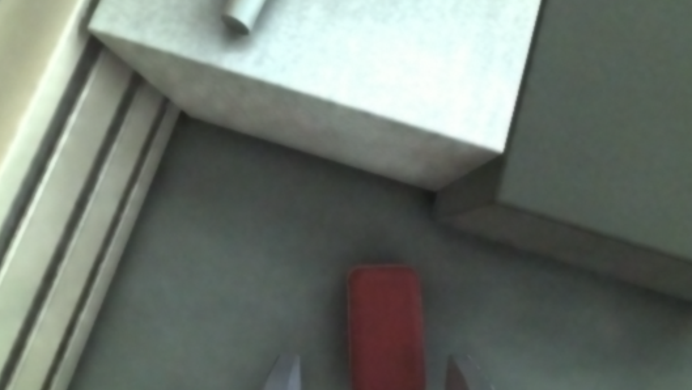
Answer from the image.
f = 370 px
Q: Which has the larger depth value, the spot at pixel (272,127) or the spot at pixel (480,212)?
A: spot at pixel (272,127)
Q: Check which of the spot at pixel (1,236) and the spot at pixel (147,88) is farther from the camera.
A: spot at pixel (147,88)
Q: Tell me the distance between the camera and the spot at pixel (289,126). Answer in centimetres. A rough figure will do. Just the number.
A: 13
